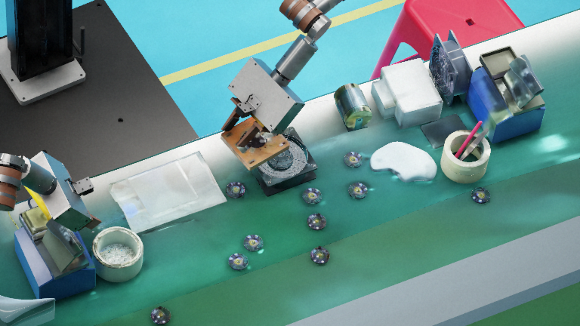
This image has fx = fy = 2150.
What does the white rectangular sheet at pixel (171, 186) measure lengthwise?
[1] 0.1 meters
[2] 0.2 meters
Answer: 2
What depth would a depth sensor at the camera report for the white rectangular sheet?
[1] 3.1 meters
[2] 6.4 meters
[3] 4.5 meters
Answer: 3
